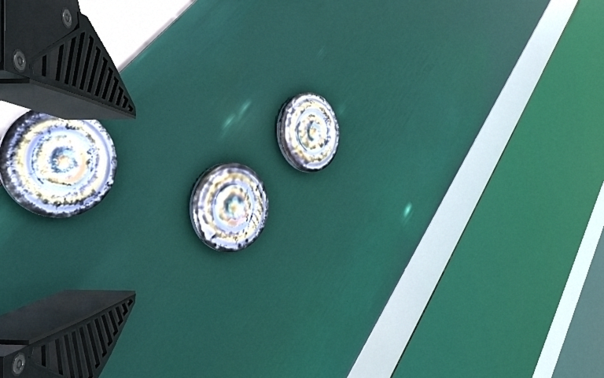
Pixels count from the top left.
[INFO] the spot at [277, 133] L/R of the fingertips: right
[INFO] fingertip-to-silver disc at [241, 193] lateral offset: 36 mm right
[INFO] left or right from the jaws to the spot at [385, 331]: right
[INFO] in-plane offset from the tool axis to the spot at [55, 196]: 29 mm left and 3 mm up
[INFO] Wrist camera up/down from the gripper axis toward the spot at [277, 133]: up
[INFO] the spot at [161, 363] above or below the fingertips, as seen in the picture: below
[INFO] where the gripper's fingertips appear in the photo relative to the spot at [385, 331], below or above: above
